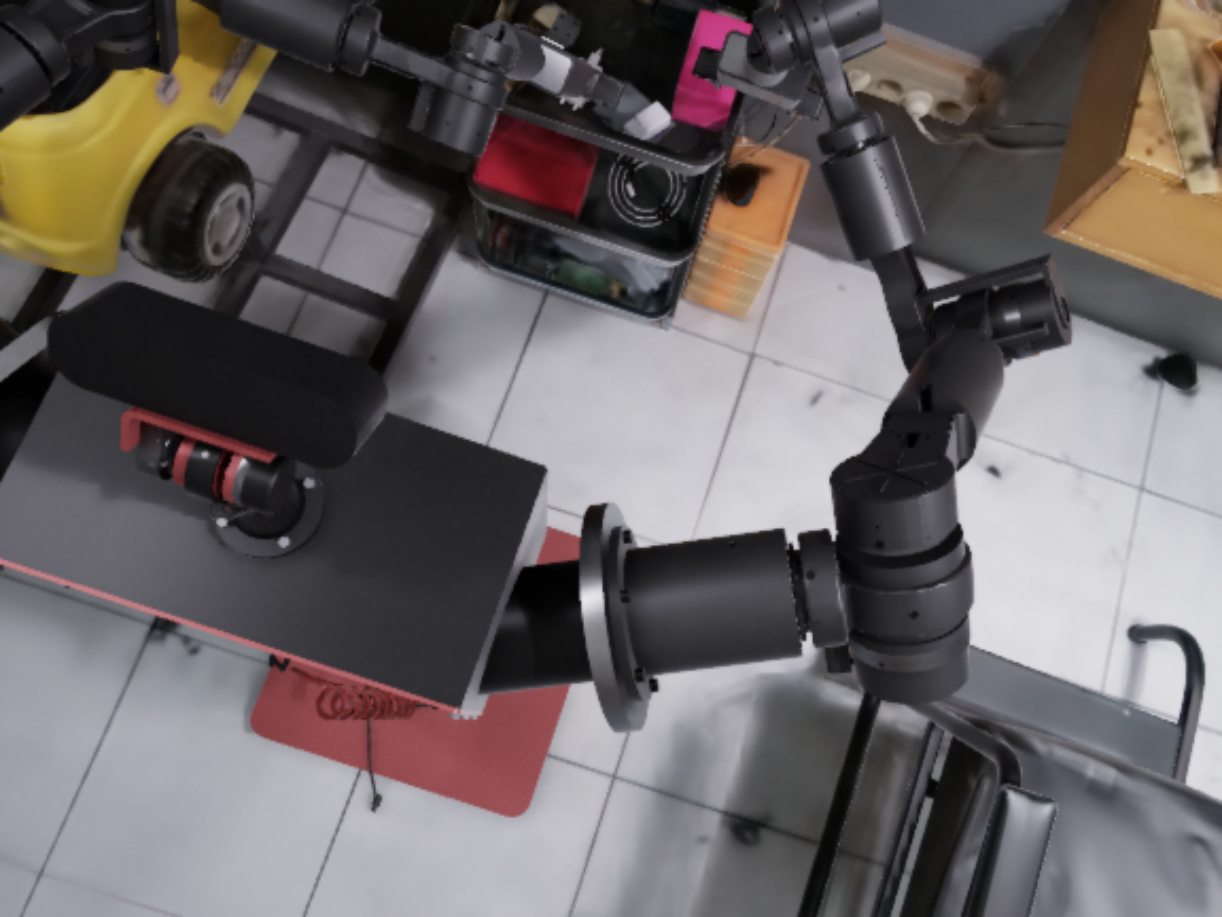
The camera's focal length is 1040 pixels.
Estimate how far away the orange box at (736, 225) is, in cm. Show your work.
Physical size ≈ 13.1 cm
Endpoints: (708, 216), (784, 241)
Size in pixels = √((784 - 708)² + (241 - 216)²) = 80 px
Depth = focal length · physical size / size in pixels = 1040 · 13.1 / 80 = 170.3 cm
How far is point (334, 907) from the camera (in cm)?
165.3
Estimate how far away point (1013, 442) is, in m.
1.999
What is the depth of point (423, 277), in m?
1.883
